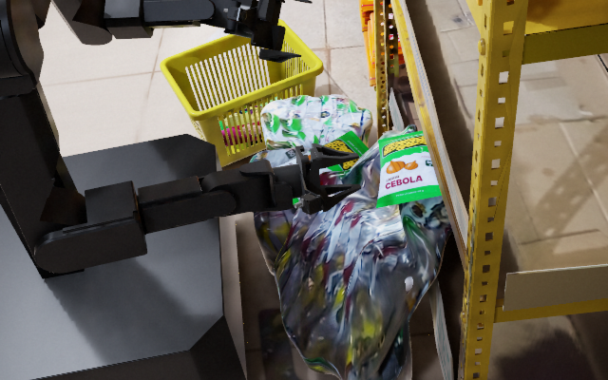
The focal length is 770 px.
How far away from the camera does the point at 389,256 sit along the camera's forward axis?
131.4 cm

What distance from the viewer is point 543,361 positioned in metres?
1.20

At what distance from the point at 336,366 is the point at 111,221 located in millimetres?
506

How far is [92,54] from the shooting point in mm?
2538

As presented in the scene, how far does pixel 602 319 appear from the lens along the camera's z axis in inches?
48.71

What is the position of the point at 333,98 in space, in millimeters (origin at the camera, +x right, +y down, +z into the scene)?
(73, -223, 1861)

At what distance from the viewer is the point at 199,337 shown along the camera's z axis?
129.2 cm

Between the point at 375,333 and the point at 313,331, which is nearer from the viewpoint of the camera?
the point at 375,333

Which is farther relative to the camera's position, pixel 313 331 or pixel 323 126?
pixel 323 126

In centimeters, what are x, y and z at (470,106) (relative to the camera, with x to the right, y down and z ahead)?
(25.7, -12.8, 118.0)

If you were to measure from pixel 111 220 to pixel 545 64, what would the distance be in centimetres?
73.1

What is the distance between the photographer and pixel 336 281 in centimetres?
142.9

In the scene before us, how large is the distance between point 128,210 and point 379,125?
85.1 cm

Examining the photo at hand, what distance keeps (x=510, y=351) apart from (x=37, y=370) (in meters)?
0.78

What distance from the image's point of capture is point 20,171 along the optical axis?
3.531 ft

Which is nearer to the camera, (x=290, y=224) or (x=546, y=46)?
(x=546, y=46)

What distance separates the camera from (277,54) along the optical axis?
1.48 metres
